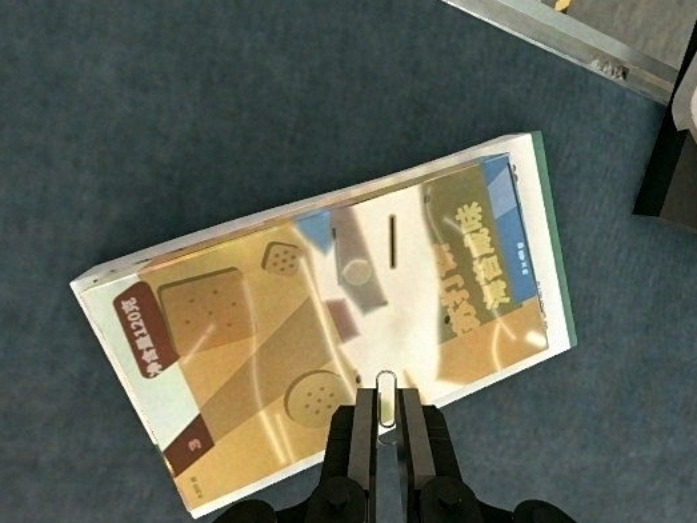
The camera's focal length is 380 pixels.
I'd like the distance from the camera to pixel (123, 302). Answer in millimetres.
129 mm
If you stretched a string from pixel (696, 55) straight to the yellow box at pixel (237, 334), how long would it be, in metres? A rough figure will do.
0.26 m
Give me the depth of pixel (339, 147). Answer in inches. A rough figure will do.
7 in
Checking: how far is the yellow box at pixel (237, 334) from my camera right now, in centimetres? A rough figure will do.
14 cm
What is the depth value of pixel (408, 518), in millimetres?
93 mm
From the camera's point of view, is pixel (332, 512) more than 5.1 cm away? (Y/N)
Y
